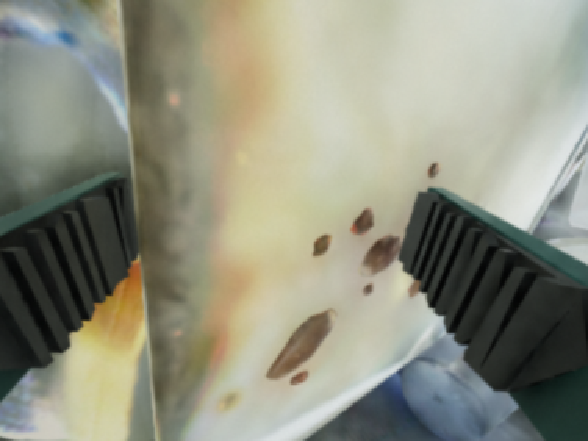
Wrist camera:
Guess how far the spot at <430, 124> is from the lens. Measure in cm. Approximately 10.0 cm.
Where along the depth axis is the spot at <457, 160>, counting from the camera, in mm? Approximately 124 mm.
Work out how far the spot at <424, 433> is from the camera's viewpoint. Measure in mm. Approximately 213 mm.
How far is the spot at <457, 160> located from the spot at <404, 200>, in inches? Approximately 1.4 in.
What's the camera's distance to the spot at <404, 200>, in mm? Approximately 110 mm.
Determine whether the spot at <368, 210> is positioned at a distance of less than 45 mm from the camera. No.
